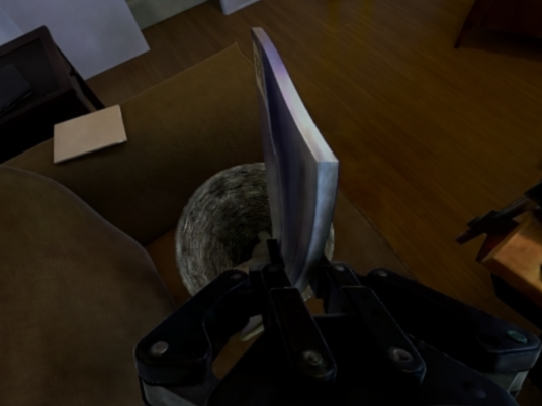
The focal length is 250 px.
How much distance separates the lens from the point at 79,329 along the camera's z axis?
35.8 centimetres

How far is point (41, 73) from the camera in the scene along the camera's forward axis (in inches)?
34.64

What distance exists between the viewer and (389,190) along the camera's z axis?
51.48 inches

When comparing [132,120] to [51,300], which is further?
[132,120]

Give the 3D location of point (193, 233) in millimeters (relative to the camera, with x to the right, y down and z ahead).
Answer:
(-157, 65, 484)

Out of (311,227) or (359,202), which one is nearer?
(311,227)

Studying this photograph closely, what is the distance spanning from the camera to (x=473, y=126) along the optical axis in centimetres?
146.7

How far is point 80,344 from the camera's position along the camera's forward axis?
1.140 ft

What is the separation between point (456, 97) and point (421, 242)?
3.113ft

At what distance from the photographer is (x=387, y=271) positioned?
0.125 meters

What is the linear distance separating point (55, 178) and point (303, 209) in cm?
72.0

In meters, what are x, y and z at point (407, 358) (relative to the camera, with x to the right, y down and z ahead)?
(0.037, 0.044, 0.069)

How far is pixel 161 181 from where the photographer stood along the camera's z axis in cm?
70.5

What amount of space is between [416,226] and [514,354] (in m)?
1.260

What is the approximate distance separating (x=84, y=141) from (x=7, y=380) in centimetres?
52.0

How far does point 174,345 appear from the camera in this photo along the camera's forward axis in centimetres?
7.2

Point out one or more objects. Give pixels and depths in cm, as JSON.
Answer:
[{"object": "purple book", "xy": [299, 191], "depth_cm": 12.7}, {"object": "beige rectangular slab", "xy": [79, 135], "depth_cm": 62.2}]

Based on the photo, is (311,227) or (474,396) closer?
(474,396)
